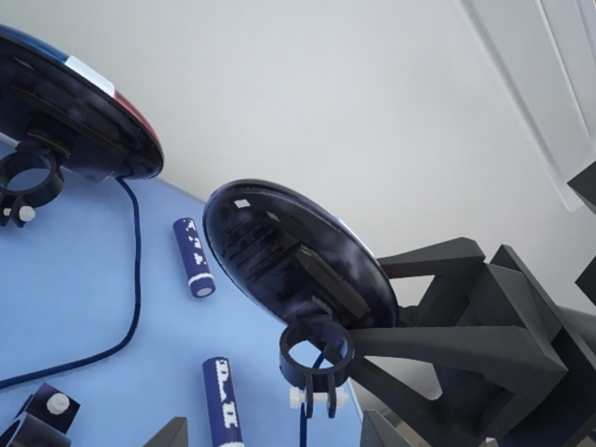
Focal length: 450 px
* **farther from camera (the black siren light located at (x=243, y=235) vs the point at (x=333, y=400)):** the black siren light located at (x=243, y=235)
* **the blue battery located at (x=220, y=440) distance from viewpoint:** 7.6 in
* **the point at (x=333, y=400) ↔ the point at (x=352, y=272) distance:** 2.2 in
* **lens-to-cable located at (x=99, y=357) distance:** 7.1 in
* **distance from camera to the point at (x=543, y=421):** 7.5 in
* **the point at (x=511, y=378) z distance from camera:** 6.7 in
